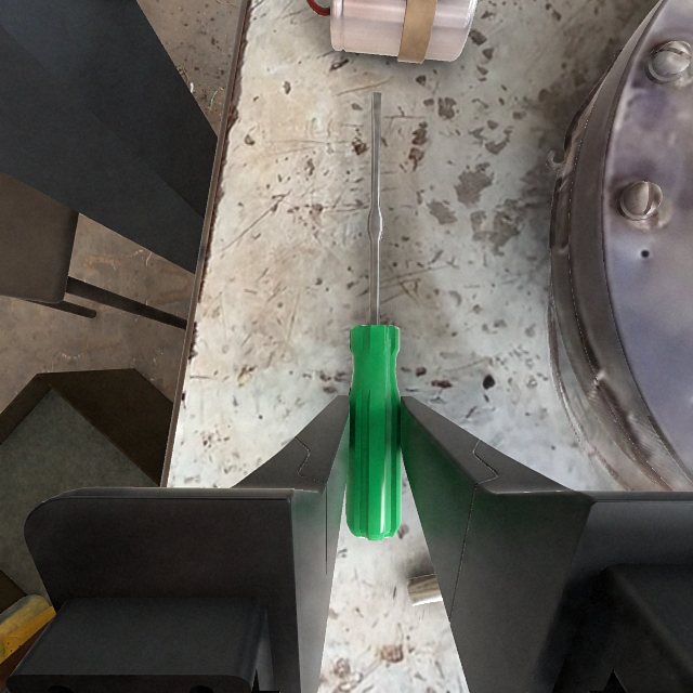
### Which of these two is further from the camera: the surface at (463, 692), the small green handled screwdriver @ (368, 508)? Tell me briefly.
That would be the surface at (463, 692).

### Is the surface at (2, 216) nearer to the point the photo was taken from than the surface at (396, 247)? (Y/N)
N.

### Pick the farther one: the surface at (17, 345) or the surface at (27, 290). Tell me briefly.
It would be the surface at (17, 345).

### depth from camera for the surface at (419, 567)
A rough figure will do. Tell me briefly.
0.13 m.

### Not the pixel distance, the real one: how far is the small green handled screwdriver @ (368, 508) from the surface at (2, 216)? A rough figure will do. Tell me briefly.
They're about 0.68 m apart.

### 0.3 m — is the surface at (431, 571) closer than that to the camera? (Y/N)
Y.

